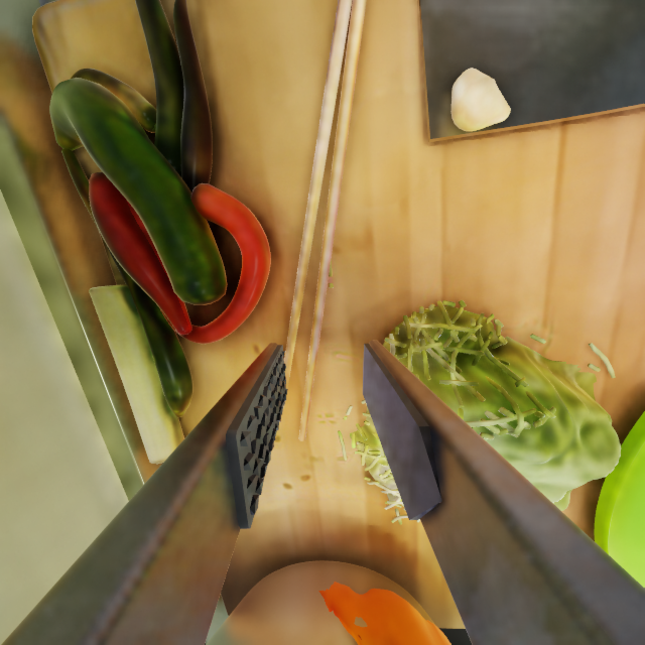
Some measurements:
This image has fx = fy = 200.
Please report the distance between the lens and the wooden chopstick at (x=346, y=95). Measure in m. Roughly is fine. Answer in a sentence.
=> The wooden chopstick at (x=346, y=95) is at a depth of 0.10 m.
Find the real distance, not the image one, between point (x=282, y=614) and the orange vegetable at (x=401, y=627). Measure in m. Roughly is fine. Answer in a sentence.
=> A straight line from point (x=282, y=614) to the orange vegetable at (x=401, y=627) would be 0.07 m long.
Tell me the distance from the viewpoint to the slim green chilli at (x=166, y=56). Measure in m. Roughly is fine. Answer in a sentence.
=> In camera coordinates, the slim green chilli at (x=166, y=56) has a depth of 0.09 m.
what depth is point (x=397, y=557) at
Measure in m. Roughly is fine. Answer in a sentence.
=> The camera depth at point (x=397, y=557) is 0.16 m.
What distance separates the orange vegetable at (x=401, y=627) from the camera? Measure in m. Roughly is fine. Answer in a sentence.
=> Looking through the camera, the orange vegetable at (x=401, y=627) is about 0.12 m away.
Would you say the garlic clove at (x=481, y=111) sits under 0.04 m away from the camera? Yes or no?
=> No
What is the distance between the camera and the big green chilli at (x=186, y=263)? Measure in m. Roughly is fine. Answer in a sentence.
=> The z-distance from the camera to the big green chilli at (x=186, y=263) is 0.10 m.
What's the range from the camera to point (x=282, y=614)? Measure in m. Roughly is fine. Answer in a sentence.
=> The camera depth at point (x=282, y=614) is 0.12 m.
